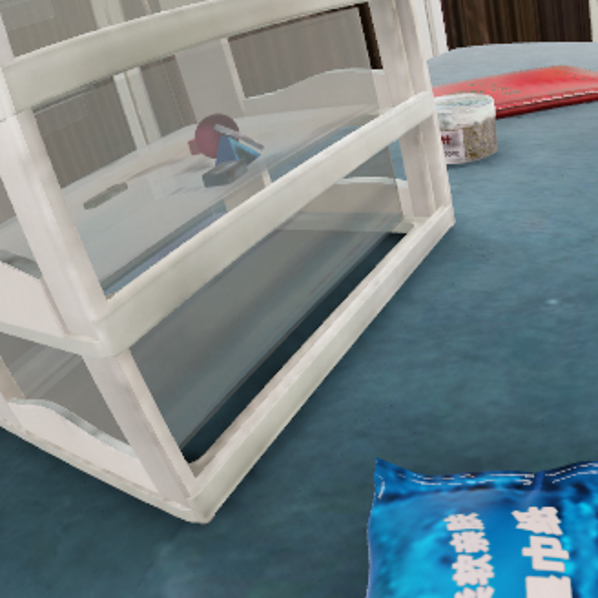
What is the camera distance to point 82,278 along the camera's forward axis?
5.31 inches

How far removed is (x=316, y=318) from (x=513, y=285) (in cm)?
8.4

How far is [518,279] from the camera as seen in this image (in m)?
0.248

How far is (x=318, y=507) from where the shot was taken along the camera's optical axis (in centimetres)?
16.6

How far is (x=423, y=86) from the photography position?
0.915 feet

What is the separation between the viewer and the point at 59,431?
0.201 metres

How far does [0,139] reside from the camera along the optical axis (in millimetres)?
124

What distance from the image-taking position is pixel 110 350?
0.142m

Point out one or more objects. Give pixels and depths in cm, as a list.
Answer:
- organizer [57, 157]: 15.0 cm
- red certificate booklet [553, 93]: 49.4 cm

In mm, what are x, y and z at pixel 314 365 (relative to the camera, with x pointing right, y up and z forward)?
(5, -23, 212)

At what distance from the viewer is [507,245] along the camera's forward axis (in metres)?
0.278

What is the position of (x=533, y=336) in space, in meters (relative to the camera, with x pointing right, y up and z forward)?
(0.084, -0.013, 0.210)

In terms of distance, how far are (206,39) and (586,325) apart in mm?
161

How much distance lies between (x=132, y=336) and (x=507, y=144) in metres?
0.353

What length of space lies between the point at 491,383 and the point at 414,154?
0.470 ft
